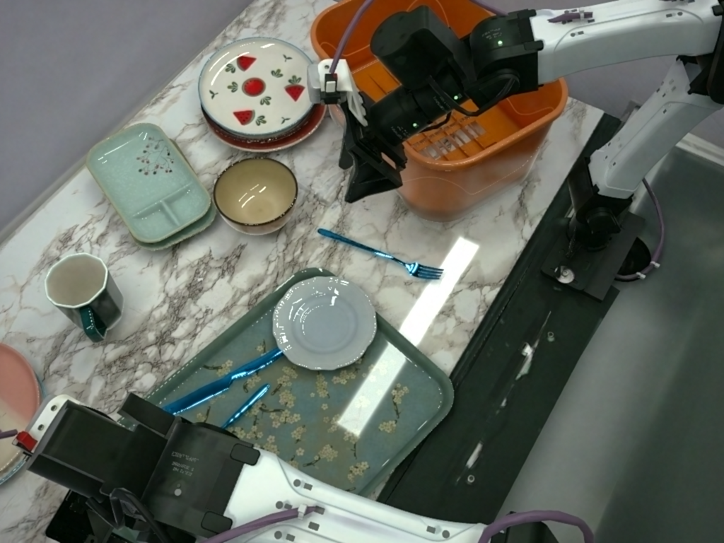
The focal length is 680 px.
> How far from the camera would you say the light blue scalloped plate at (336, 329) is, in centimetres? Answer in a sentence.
The camera is 98.5 cm from the light blue scalloped plate at (336, 329).
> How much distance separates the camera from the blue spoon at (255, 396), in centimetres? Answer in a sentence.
I'd estimate 94.2 cm.
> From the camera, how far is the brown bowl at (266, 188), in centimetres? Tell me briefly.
Around 110.9 cm.
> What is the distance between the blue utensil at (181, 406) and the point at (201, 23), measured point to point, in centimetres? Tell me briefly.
Roughly 73.6 cm.
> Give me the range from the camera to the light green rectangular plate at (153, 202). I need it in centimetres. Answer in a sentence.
Its depth is about 109.2 cm.
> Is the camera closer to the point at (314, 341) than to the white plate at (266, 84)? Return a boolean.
True
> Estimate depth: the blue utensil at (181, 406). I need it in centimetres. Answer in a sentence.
The blue utensil at (181, 406) sits about 93.8 cm away.
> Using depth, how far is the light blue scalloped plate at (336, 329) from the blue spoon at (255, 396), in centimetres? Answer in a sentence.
I get 14.9 cm.
